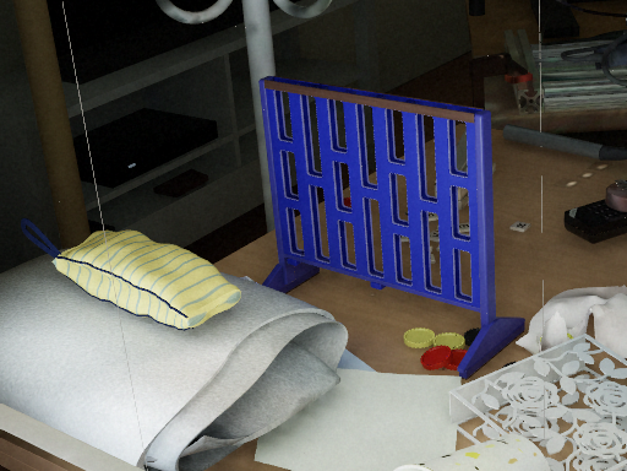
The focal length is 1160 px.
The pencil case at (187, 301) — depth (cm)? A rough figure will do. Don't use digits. Ninety-nine centimetres.
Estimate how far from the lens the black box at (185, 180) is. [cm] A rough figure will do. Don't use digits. Two hundred ninety-nine centimetres.
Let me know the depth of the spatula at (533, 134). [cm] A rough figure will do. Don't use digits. One hundred fifty-nine centimetres.
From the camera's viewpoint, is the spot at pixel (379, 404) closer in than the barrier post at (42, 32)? Yes.
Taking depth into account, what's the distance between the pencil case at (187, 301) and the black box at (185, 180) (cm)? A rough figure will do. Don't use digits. Two hundred three centimetres.
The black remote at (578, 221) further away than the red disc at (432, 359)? Yes.
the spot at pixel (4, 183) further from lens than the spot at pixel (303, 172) Yes.
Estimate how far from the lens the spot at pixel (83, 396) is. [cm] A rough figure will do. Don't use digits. Ninety-five centimetres.
